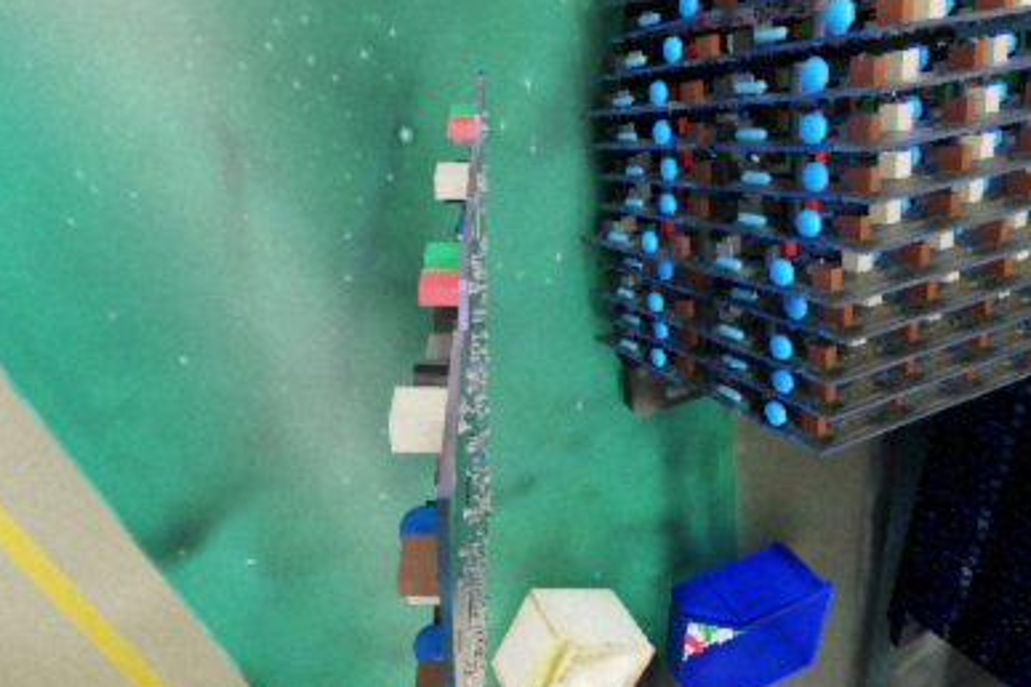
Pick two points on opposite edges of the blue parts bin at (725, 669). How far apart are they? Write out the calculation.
Physical span ~ 12.1 cm
Opposite edges: (722, 564), (776, 684)
Span in pixels = sqrt((776 - 722)**2 + (684 - 564)**2) = 132 px
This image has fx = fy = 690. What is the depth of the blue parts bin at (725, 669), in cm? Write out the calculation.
Depth = focal length * physical span / span in pixels = 690 * 12.1 / 132 = 63.2 cm
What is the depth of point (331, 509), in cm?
40.3
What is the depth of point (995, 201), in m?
0.25
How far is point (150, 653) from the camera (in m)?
1.29
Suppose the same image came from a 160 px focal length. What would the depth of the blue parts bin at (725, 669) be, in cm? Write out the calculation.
Depth = focal length * physical span / span in pixels = 160 * 12.1 / 132 = 14.7 cm
